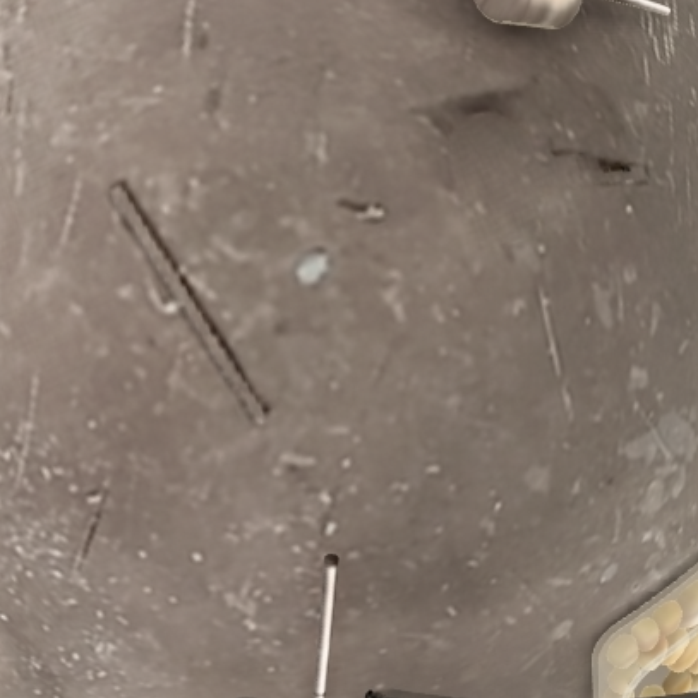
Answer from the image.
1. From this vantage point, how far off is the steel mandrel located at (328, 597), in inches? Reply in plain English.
The steel mandrel located at (328, 597) sits 3.3 in from the camera.
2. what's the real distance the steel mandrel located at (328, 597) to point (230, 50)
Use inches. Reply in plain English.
The distance of the steel mandrel located at (328, 597) from point (230, 50) is about 3.9 in.
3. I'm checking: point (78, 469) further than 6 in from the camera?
No.
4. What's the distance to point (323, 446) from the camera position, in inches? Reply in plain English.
Looking through the camera, point (323, 446) is about 3.3 in away.
